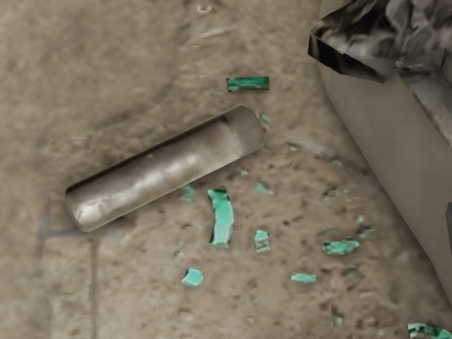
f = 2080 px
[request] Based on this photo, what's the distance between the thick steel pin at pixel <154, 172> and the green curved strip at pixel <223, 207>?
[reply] 0.06 m.
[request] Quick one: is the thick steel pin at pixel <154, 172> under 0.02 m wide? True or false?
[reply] False.
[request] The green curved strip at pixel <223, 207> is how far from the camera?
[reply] 1.50 m.
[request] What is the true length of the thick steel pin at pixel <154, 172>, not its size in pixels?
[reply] 0.16 m.
